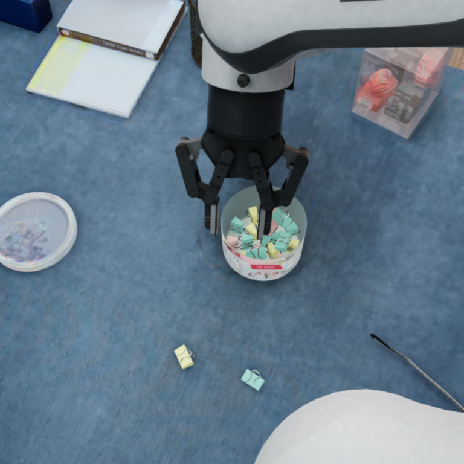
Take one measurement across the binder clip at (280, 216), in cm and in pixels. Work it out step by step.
Actual size ≈ 2.2 cm
Edges: (274, 211), (289, 223)
Apparent size = sqrt((289 - 274)^2 + (223 - 211)^2) = 19 px
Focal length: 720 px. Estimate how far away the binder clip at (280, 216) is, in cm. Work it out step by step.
Distance from the camera = focal length * actual size / apparent size = 720 * 2.2 / 19 = 83.4 cm
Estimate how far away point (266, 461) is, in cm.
34.1
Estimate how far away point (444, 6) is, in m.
0.43
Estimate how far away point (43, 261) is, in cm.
80.2
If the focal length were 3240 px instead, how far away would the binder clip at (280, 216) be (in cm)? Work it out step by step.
Distance from the camera = focal length * actual size / apparent size = 3240 * 2.2 / 19 = 375.2 cm
